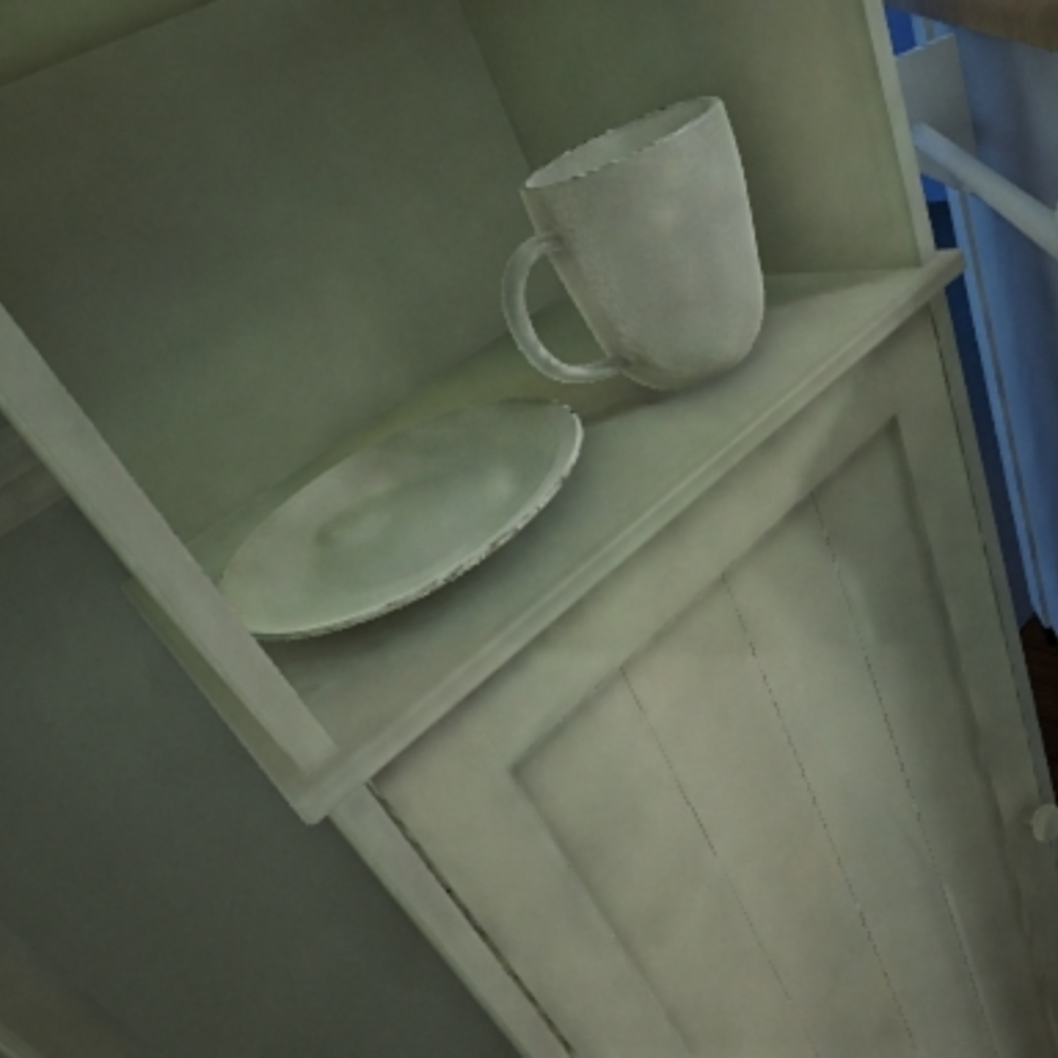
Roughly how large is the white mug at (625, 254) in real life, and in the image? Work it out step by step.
Actual size ≈ 12.9 cm
Edge pixels: (603, 132), (650, 387)
Size in pixels = √((650 - 603)² + (387 - 132)²) = 259 px
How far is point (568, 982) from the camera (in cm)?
38.6
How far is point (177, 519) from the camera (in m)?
0.530
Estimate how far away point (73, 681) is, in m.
0.546
